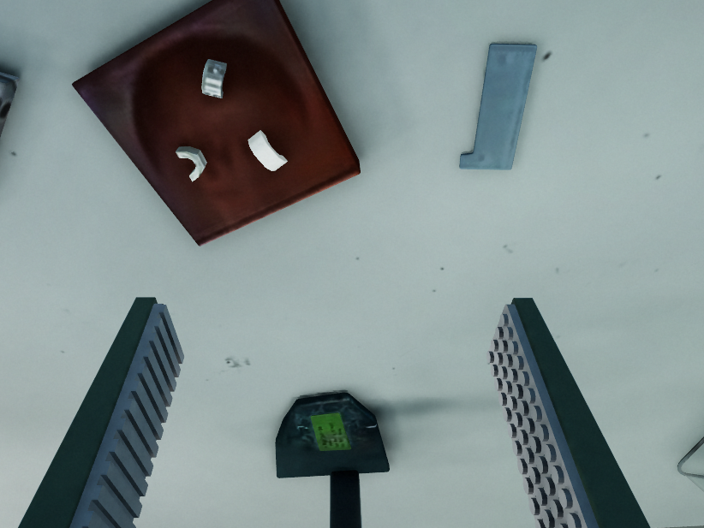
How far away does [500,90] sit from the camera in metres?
0.235

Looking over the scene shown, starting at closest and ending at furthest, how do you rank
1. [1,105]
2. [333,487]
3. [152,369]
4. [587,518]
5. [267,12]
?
1. [587,518]
2. [152,369]
3. [267,12]
4. [1,105]
5. [333,487]

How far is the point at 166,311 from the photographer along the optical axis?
0.115 m

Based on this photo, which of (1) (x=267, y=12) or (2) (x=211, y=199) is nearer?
(1) (x=267, y=12)

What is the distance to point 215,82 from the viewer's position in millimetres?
207

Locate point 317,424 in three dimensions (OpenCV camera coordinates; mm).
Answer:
(-27, 122, 367)

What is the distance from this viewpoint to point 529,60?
0.228 meters

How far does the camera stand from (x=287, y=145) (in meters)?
0.232

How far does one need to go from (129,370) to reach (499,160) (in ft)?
0.710

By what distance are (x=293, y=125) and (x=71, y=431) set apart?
0.171 metres

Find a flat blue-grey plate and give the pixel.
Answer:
(492, 114)

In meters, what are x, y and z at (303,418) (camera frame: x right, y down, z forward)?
(-0.037, 0.116, 0.364)

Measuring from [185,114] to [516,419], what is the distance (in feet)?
0.638

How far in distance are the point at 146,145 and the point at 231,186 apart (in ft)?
0.152

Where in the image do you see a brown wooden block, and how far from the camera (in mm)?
(285, 90), 217 mm

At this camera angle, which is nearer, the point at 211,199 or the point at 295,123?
the point at 295,123

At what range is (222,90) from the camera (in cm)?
21.2

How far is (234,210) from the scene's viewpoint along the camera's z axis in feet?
0.828

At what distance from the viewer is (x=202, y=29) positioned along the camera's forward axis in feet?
0.659
